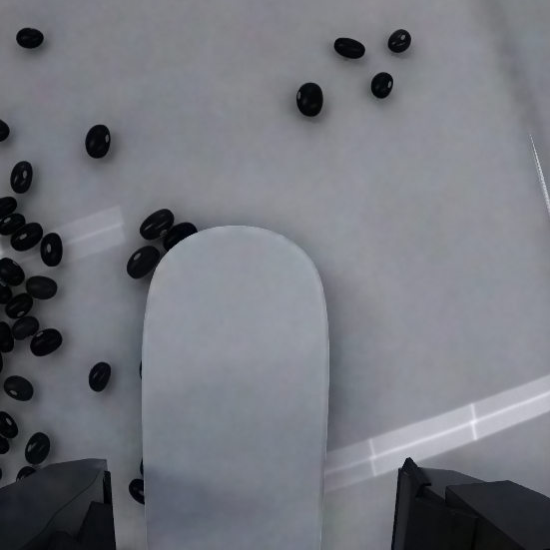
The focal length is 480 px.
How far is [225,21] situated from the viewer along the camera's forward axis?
0.123 metres

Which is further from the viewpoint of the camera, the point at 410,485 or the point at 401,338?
the point at 401,338

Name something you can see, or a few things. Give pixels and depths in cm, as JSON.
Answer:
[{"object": "white brush", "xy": [203, 542], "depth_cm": 8.2}]

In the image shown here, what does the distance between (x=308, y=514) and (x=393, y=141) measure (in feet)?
0.307

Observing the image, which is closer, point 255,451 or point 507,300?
point 255,451

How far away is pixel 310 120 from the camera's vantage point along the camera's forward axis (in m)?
0.121

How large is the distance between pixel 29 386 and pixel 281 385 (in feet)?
0.214

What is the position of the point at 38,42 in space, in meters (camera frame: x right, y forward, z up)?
(-0.065, 0.116, 0.070)

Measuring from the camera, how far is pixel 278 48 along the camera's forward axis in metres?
0.123

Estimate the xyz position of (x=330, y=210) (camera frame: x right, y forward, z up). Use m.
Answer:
(0.014, 0.119, 0.016)

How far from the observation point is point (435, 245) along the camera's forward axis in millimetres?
120

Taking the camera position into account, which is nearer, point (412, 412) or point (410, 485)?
point (410, 485)

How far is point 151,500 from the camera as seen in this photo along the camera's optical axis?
8.2cm

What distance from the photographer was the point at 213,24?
0.123m

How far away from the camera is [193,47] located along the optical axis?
122mm

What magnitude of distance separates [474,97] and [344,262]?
6.5 cm

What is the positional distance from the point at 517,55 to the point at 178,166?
0.348 feet

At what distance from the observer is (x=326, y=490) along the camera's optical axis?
0.364 feet
